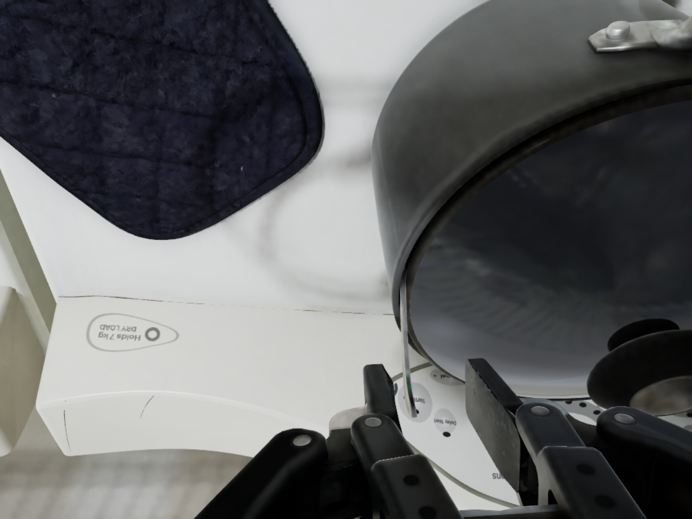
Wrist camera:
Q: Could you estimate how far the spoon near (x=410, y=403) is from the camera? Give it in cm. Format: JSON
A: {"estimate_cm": 16.8}
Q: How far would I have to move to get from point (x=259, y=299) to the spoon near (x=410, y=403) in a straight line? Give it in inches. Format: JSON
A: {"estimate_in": 9.6}
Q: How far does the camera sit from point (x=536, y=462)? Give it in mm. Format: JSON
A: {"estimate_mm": 104}
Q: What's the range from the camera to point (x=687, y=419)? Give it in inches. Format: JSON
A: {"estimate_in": 17.2}
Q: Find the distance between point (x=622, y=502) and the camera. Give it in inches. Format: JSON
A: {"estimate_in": 3.2}
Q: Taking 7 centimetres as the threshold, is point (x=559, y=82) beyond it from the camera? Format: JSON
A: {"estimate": true}
